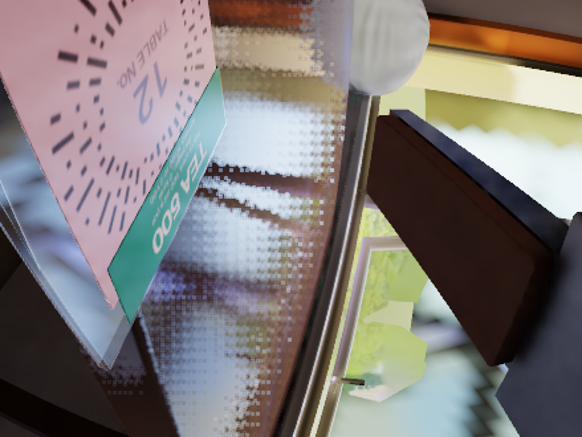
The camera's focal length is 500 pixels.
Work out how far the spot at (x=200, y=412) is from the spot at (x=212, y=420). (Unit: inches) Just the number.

2

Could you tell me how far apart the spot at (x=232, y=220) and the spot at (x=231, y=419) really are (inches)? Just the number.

8

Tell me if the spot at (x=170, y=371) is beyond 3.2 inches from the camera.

Yes.

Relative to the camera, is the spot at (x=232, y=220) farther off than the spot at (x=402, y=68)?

No.

